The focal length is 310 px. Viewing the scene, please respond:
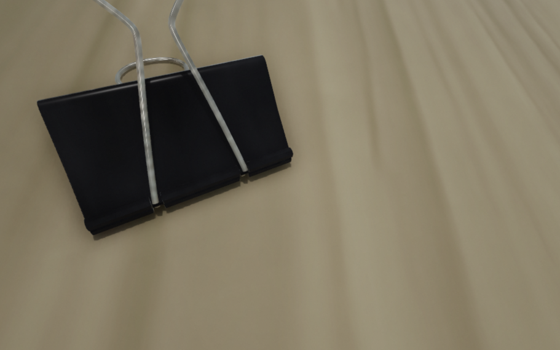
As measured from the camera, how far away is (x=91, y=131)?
6.7cm

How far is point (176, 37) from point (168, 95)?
0.042 ft

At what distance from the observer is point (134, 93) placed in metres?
0.069

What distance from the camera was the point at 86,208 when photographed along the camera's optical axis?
0.068m

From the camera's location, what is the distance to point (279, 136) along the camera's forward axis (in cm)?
8.4

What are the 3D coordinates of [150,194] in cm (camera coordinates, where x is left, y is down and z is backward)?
(3.0, 0.4, -7.3)

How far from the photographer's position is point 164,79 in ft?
0.232

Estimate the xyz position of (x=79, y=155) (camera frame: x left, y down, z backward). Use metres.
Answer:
(0.042, -0.004, -0.067)

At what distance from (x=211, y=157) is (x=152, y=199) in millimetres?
16

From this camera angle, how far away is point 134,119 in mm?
70

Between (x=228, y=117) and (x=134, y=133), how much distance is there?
0.071 ft

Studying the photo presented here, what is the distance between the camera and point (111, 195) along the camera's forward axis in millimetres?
70

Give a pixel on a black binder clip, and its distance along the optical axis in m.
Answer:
(130,143), 0.070 m

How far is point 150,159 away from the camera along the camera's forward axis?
0.069m

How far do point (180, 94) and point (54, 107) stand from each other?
2.4 cm
